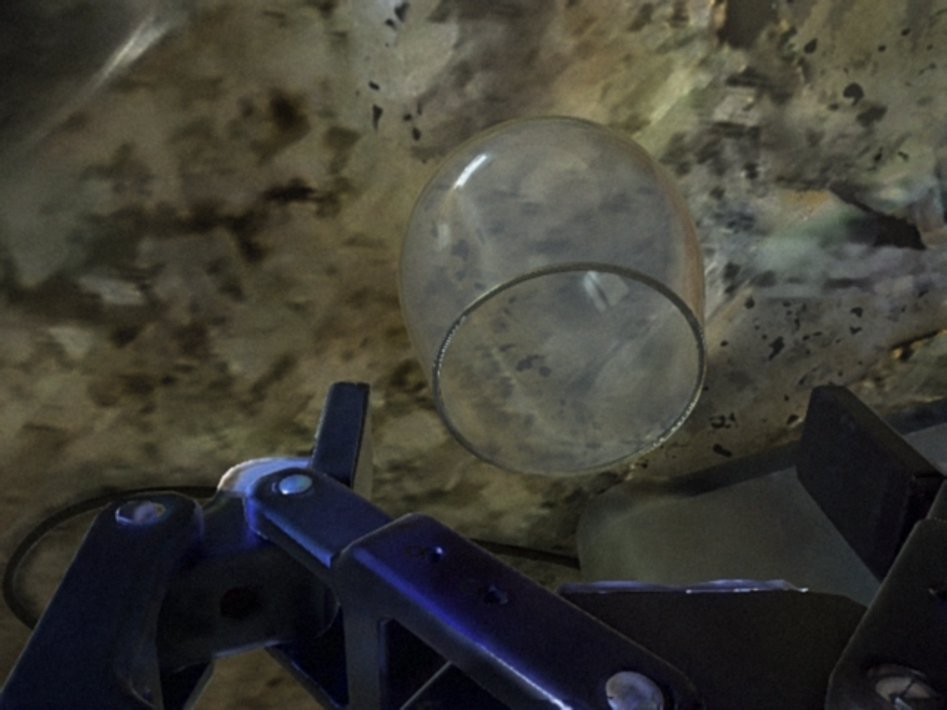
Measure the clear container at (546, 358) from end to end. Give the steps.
Real span ≈ 9.6 cm
Edges: (524, 116), (584, 476)
Span in the image = √((584 - 524)² + (476 - 116)²) = 365 px
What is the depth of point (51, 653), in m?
0.080
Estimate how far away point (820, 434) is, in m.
0.154
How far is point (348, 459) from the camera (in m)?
0.124
